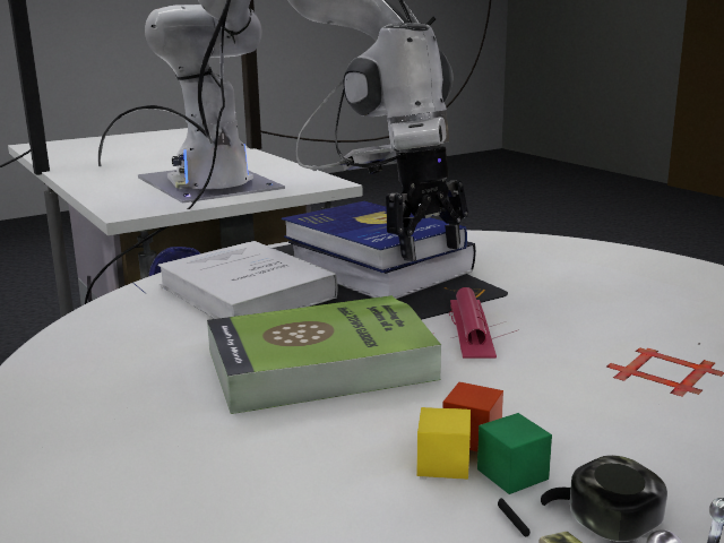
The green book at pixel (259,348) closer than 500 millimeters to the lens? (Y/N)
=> N.
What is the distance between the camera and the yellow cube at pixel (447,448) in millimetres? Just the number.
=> 765
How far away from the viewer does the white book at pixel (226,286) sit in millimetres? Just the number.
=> 1182
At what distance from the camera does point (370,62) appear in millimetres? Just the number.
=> 1184
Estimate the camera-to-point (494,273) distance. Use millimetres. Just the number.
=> 1344
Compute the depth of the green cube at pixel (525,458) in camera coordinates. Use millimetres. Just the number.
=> 745
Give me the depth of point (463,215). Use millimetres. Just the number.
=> 1247
